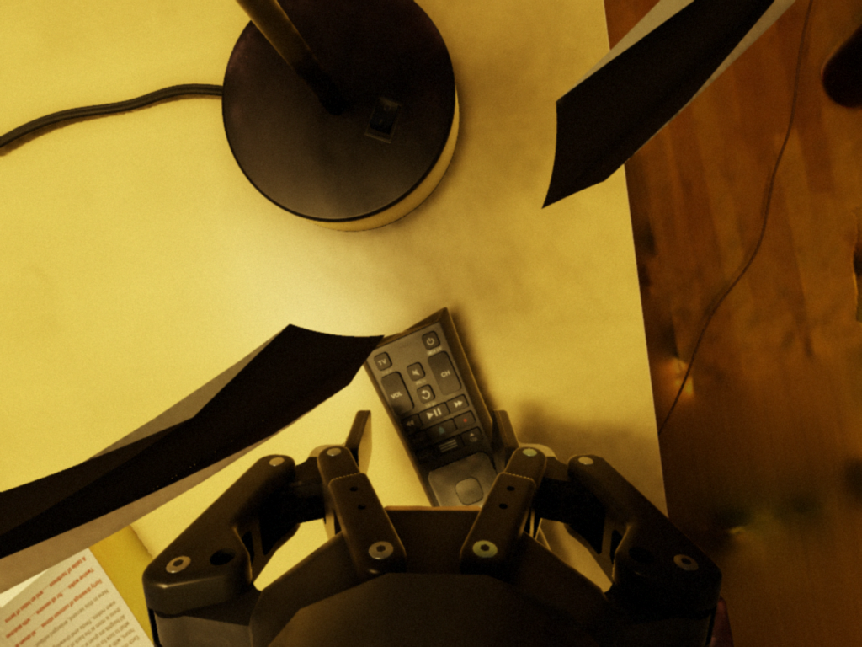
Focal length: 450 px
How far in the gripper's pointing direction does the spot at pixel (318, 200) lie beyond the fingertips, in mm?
38 millimetres
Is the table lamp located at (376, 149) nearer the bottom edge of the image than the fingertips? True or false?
False
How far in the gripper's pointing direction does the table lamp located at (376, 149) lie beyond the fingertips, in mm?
39 millimetres
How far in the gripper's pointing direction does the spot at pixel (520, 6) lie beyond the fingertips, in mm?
76 millimetres
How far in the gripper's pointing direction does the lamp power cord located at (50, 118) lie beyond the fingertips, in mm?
90 millimetres
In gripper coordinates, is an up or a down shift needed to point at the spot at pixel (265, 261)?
Up
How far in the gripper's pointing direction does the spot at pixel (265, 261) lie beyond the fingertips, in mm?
68 millimetres
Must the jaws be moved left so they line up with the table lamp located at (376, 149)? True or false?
True
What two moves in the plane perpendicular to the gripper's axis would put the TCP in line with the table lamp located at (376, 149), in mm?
27 millimetres to the left / 127 millimetres up
